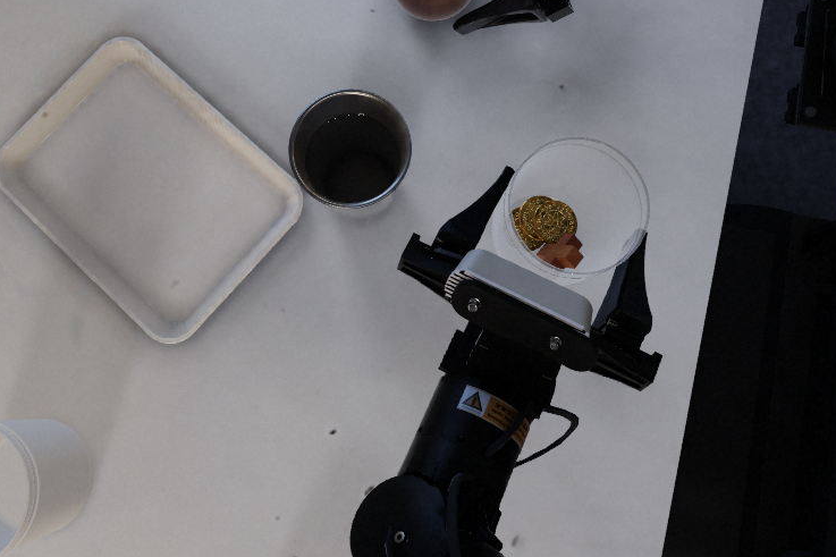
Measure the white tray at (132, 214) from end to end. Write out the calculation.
Actual span: about 23.8 cm
Edges: (53, 94), (243, 278)
Apparent span = sqrt((243 - 53)^2 + (278 - 94)^2) = 264 px
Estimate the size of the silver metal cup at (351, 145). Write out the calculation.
Actual span: about 9.0 cm
Edges: (321, 202), (379, 95)
Apparent span = sqrt((379 - 321)^2 + (202 - 95)^2) = 122 px
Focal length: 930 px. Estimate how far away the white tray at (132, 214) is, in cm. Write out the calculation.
Distance from the camera = focal length * actual span / apparent span = 930 * 23.8 / 264 = 83.8 cm
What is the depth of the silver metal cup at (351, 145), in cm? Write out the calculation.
Distance from the camera = focal length * actual span / apparent span = 930 * 9.0 / 122 = 68.6 cm
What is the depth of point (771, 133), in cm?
150.7
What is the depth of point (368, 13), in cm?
83.0
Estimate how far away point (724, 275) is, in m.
1.29
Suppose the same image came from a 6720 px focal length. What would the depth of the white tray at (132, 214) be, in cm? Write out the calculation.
Distance from the camera = focal length * actual span / apparent span = 6720 * 23.8 / 264 = 605.8 cm
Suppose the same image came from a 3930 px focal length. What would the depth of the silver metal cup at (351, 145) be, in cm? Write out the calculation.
Distance from the camera = focal length * actual span / apparent span = 3930 * 9.0 / 122 = 289.9 cm
